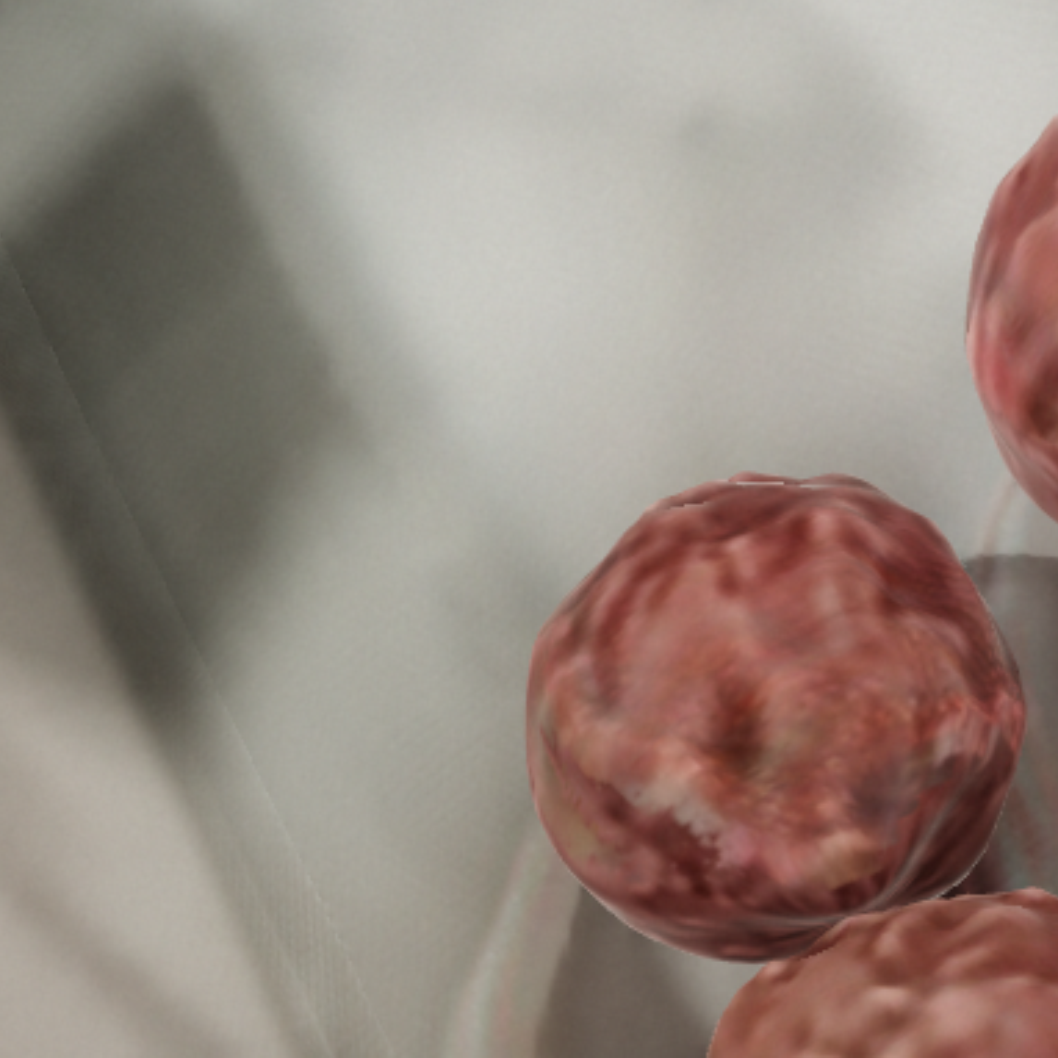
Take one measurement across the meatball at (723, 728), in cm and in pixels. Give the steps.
Actual span: about 6.1 cm
Edges: (535, 805), (994, 618)
Span in the image = sqrt((994 - 535)^2 + (805 - 618)^2) = 496 px
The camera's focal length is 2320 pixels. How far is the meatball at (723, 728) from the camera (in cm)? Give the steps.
Distance = focal length * actual span / span in the image = 2320 * 6.1 / 496 = 28.5 cm
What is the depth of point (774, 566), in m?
0.278
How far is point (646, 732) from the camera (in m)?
0.275
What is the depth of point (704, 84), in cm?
37.6
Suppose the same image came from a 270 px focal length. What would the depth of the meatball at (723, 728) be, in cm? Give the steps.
Distance = focal length * actual span / span in the image = 270 * 6.1 / 496 = 3.3 cm
